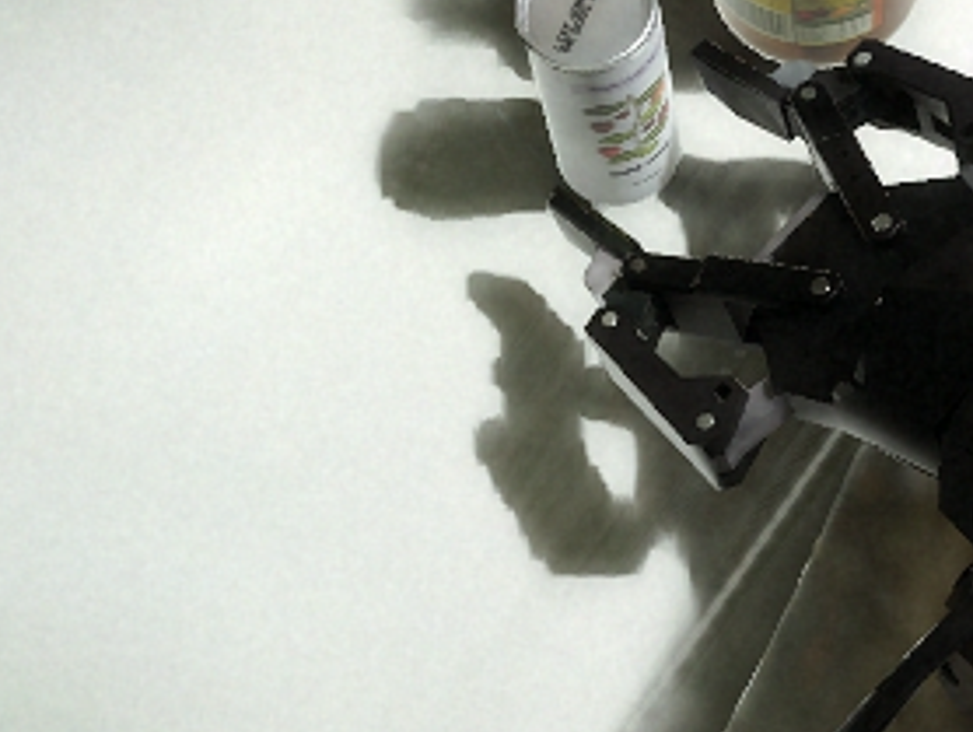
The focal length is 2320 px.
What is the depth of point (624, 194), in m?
0.74
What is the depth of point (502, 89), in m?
0.76
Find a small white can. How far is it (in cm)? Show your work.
Location: (603, 117)
Edge pixels: (539, 92), (664, 55)
Size in the image = √((664 - 539)² + (92 - 55)²) = 130 px
Physical size ≈ 3.9 cm
Distance from the camera = focal length × physical size / size in the image = 2320 × 3.9 / 130 = 69.6 cm
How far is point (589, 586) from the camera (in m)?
0.70
